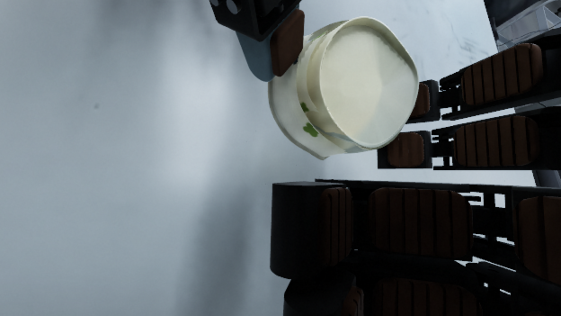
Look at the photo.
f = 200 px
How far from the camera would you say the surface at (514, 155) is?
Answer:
around 7.4 centimetres
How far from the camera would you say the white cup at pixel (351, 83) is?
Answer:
around 9.2 centimetres
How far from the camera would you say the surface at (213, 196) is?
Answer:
around 15.6 centimetres
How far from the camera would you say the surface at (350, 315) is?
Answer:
around 4.1 centimetres
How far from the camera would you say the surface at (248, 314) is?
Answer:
around 14.5 centimetres
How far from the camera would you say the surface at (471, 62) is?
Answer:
around 32.4 centimetres
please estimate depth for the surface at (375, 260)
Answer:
around 6.3 centimetres
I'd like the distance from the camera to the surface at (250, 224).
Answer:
around 16.0 centimetres
